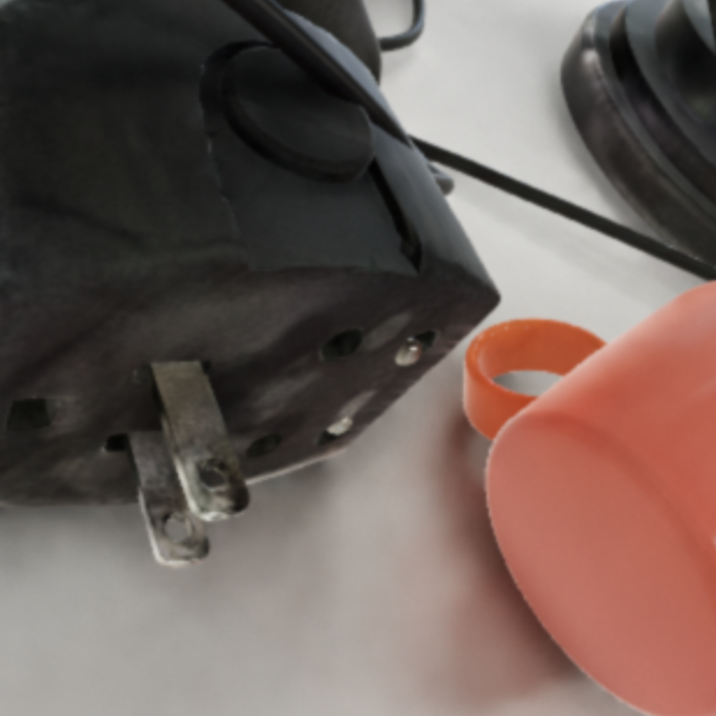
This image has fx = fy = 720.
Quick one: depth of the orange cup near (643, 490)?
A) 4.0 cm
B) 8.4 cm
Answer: B)
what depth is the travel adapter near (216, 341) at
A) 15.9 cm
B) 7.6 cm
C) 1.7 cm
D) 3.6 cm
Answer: B)
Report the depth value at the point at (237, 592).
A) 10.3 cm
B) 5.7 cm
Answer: A)
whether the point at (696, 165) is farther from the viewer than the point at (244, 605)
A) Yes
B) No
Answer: A)
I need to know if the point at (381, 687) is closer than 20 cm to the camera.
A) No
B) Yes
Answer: B)
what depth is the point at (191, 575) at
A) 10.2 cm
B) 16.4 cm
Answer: A)
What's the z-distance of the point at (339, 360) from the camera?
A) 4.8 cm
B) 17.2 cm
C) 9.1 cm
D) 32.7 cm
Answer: C)
